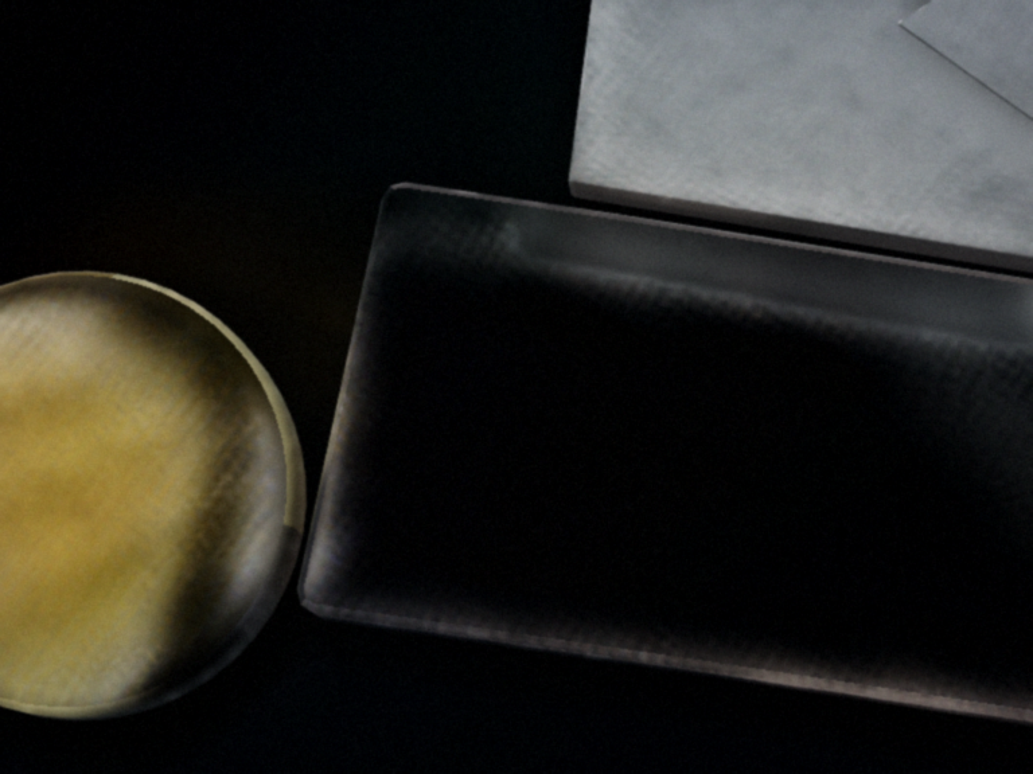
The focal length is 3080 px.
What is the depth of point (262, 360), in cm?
57.7
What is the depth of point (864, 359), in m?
0.549
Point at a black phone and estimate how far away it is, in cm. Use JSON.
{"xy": [709, 539], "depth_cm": 54.5}
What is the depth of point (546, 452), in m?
0.550
